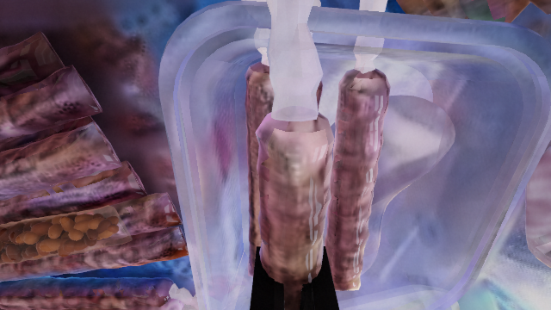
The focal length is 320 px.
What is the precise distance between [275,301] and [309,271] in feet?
0.045

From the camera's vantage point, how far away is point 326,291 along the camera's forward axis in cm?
9.8

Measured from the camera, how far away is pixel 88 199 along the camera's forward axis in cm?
16.2

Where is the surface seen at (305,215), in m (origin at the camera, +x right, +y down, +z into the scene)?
(0.008, 0.017, 0.087)

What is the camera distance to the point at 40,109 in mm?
134

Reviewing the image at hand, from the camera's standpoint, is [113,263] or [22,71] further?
[113,263]

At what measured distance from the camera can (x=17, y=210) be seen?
6.54 inches

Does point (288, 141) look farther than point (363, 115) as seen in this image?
No

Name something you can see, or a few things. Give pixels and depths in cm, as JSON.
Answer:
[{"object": "clear bag", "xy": [34, 244], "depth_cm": 15.5}, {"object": "tied filled bag", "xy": [284, 176], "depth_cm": 8.1}]

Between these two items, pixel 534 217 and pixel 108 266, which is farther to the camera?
pixel 108 266

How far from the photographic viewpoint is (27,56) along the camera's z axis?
0.425 feet

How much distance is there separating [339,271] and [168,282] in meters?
0.122

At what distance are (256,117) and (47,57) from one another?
92 millimetres

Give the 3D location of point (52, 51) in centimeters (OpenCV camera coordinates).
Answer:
(-9.5, -4.4, 13.4)

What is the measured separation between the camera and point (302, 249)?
9.3 centimetres

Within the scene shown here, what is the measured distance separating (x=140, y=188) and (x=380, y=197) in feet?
0.422

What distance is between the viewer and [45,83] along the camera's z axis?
0.134 m

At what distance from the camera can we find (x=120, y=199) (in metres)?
0.167
